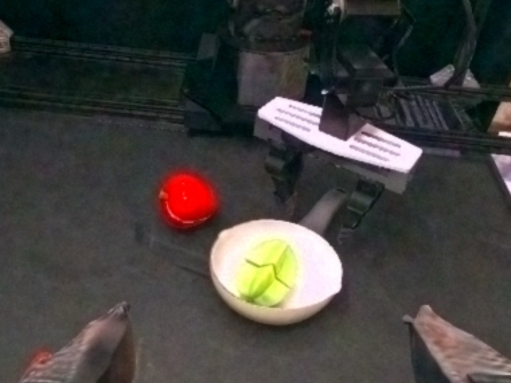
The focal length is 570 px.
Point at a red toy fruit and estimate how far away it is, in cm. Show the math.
Position in the image: (179, 196)
Edges: (169, 180), (206, 217)
Apparent span = sqrt((206 - 169)**2 + (217 - 180)**2) = 52 px
Real span ~ 5.4 cm
Distance from the camera = focal length * real span / apparent span = 570 * 5.4 / 52 = 59.2 cm
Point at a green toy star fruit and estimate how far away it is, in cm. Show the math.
Position in the image: (258, 284)
Edges: (235, 281), (290, 289)
Apparent span = sqrt((290 - 235)**2 + (289 - 281)**2) = 56 px
Real span ~ 4.9 cm
Distance from the camera = focal length * real span / apparent span = 570 * 4.9 / 56 = 49.9 cm
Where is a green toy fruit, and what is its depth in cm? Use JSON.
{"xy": [279, 250], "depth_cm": 50.9}
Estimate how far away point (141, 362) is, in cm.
45.2
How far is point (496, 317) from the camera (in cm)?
52.8
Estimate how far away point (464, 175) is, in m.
0.72
